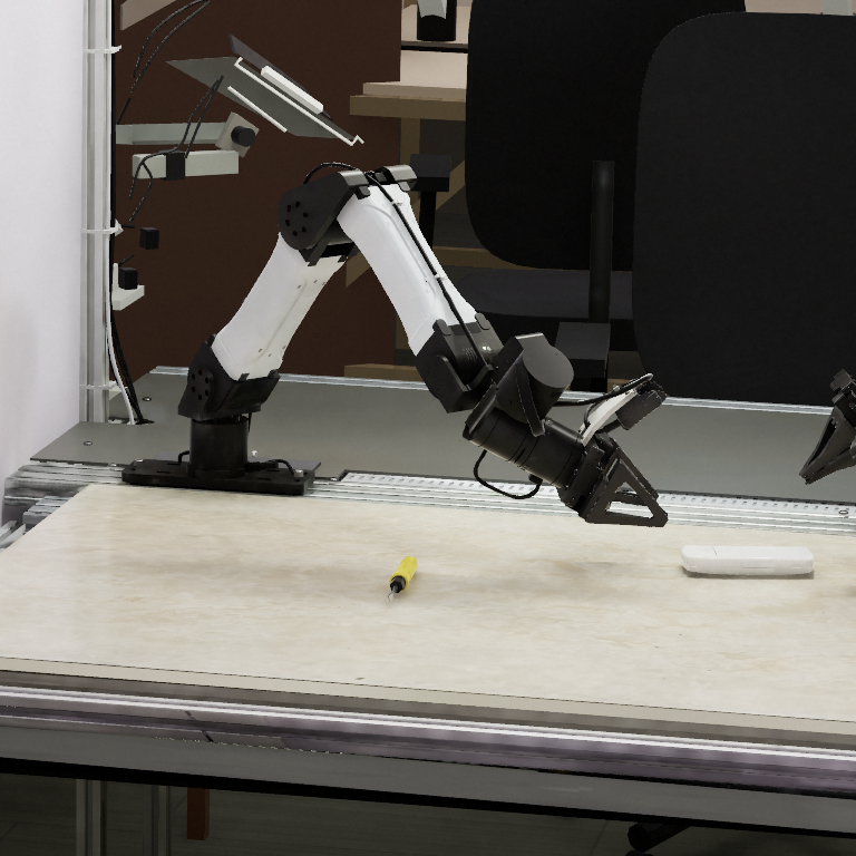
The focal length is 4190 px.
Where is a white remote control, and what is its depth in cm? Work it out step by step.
Pixel: (784, 560)
Endpoints: (681, 560), (813, 560)
Span in the image = 813 - 681 = 132 px
Real span: about 13.2 cm
Depth = focal length * real span / span in the image = 4190 * 13.2 / 132 = 419.0 cm
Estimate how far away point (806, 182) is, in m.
5.860
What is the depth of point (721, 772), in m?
3.650
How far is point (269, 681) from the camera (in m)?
3.763
